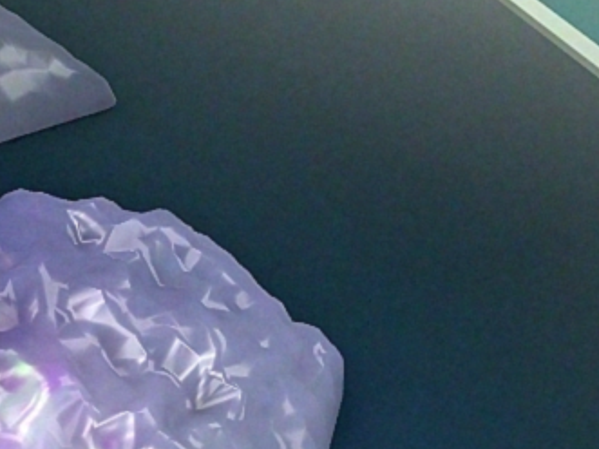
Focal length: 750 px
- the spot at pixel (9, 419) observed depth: 11 cm
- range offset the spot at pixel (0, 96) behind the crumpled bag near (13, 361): 7 cm
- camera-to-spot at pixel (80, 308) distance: 13 cm
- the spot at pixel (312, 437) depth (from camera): 14 cm
